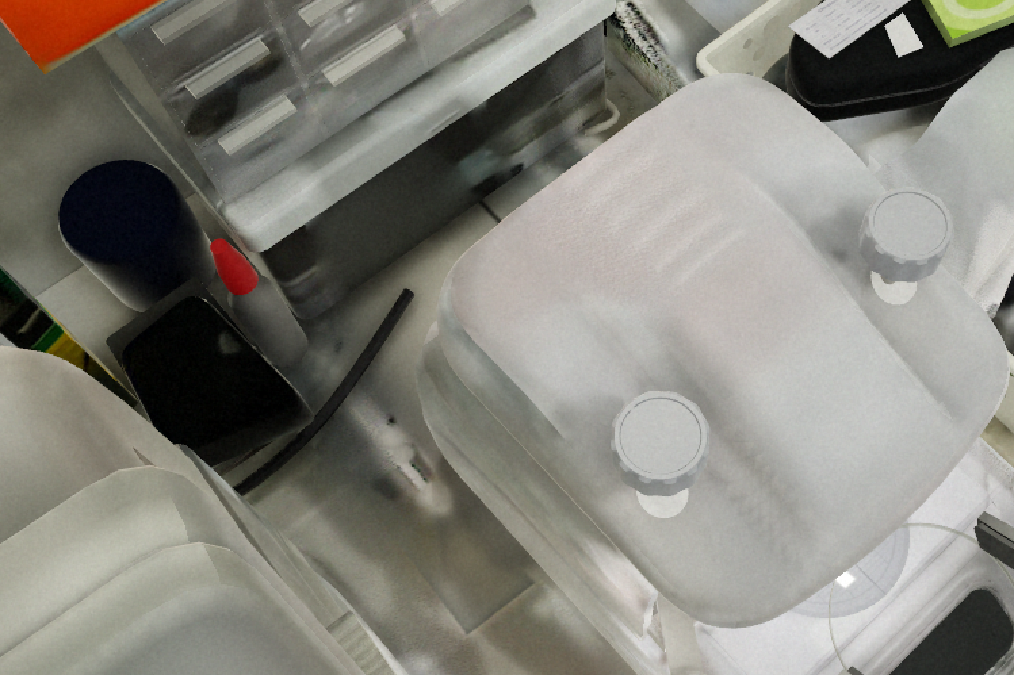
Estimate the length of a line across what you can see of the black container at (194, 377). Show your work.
True size ≈ 7.7 cm
Endpoints: (145, 328), (261, 444)
Size in pixels = sqrt((261 - 145)^2 + (444 - 328)^2) = 164 px
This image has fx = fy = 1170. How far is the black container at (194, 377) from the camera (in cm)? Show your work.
Distance = focal length * true size / size in pixels = 1170 * 7.7 / 164 = 54.9 cm
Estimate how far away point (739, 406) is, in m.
0.37
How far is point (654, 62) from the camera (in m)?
0.68
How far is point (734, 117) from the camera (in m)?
0.42
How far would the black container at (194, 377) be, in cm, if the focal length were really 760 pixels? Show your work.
Distance = focal length * true size / size in pixels = 760 * 7.7 / 164 = 35.7 cm
